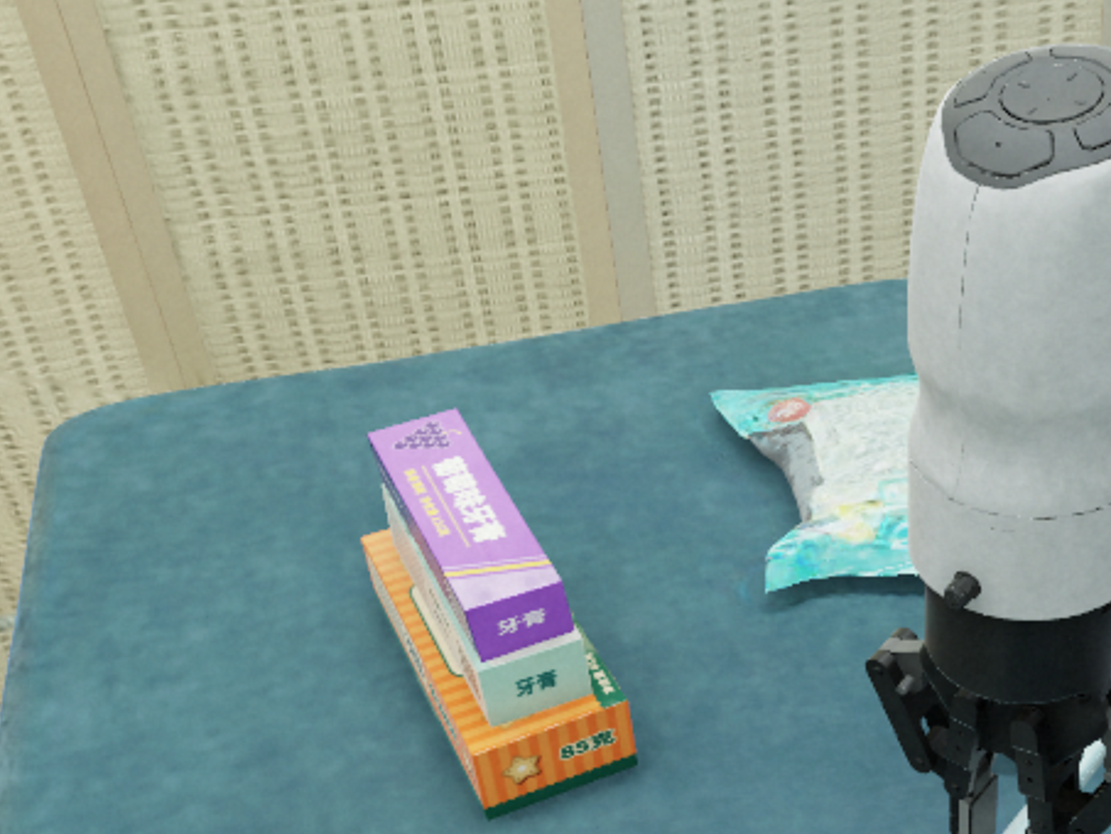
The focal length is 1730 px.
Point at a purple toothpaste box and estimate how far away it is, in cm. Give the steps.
Position in the image: (445, 521)
Edge pixels: (424, 558), (516, 507)
Size in the image = √((516 - 424)² + (558 - 507)²) = 105 px
Physical size ≈ 5.8 cm
Distance = focal length × physical size / size in the image = 1730 × 5.8 / 105 = 95.6 cm
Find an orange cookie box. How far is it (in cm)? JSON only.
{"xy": [577, 727], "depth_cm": 93.8}
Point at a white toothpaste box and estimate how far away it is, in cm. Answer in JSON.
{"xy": [562, 663], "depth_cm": 92.5}
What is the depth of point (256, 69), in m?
1.503
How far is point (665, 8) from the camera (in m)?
1.517
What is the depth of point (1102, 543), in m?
0.598
